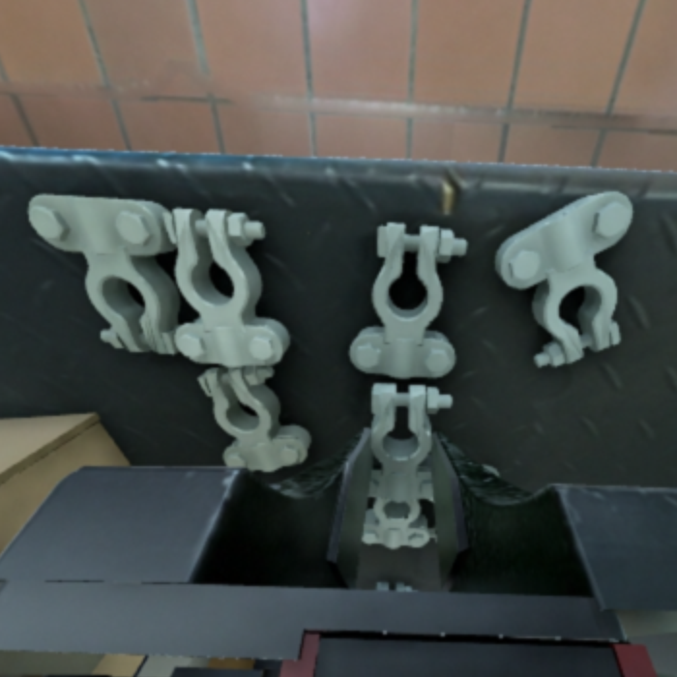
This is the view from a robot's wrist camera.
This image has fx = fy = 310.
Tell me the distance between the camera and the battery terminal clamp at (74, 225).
0.150 m
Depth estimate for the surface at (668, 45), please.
0.774 m
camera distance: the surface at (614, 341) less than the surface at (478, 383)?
yes
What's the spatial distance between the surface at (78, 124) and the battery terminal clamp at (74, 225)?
1.312 m
